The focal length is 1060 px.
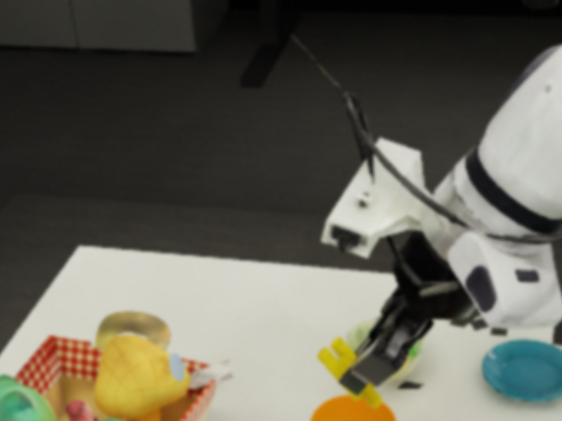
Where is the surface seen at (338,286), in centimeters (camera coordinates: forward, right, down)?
(126.9, 6.8, 9.1)

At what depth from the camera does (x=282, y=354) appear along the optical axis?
3.821ft

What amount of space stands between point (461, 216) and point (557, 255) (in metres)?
1.974

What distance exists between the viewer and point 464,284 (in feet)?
2.506

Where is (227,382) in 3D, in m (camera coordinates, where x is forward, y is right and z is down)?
(1.128, -0.057, 0.184)

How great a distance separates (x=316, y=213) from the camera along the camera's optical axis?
9.479 ft

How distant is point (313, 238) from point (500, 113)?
2049 mm

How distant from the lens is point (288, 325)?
120.9 cm

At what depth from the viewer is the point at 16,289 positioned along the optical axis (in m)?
2.655

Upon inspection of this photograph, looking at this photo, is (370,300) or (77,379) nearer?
(77,379)

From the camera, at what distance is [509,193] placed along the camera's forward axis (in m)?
0.733

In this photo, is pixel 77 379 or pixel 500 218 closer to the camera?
pixel 500 218

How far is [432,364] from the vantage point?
1.135m

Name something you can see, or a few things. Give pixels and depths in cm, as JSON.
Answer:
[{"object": "round blue disc", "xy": [518, 370], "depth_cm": 111.4}, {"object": "toy pineapple", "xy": [154, 380], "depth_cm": 92.9}]

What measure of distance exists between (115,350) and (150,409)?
6.4cm

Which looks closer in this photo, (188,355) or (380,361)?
(380,361)

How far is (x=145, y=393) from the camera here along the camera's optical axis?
937 millimetres

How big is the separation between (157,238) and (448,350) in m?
1.751
